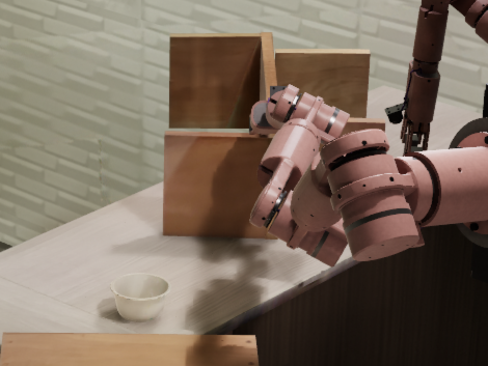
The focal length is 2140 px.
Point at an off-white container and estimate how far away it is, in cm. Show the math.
Position in the image: (129, 297)
Opposite edges: (115, 297), (165, 297)
Size in pixels = 165 - 115 = 50 px
Real size ≈ 7.4 cm
Depth = focal length × real size / size in pixels = 2140 × 7.4 / 50 = 316.7 cm
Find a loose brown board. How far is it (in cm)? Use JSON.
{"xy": [192, 361], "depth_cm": 301.5}
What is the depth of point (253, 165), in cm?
340.7
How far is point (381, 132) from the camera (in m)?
2.593
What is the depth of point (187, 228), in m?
3.453
